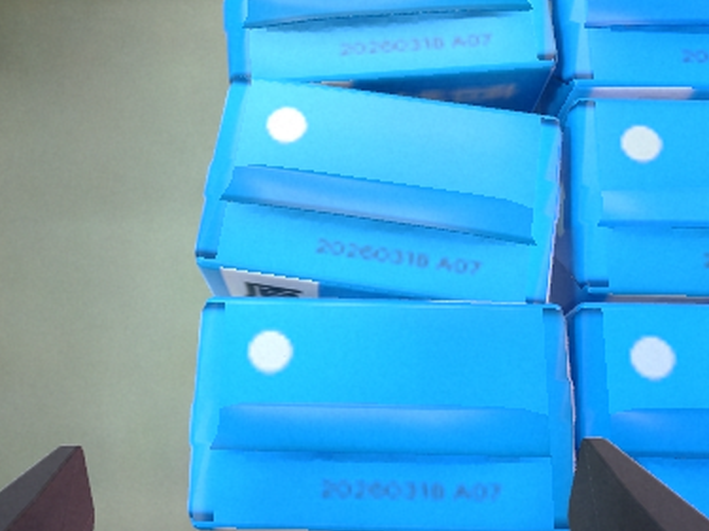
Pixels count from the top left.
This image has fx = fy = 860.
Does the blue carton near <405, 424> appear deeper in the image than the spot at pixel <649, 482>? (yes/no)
Yes.
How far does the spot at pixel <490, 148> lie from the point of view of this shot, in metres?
The depth is 0.161 metres.
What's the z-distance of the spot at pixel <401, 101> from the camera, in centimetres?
16.3 centimetres from the camera.
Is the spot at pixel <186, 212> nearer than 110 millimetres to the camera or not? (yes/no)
No.
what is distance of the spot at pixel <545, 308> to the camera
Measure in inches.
5.9 inches, roughly.
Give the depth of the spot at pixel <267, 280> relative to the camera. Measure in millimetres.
Around 155 millimetres.
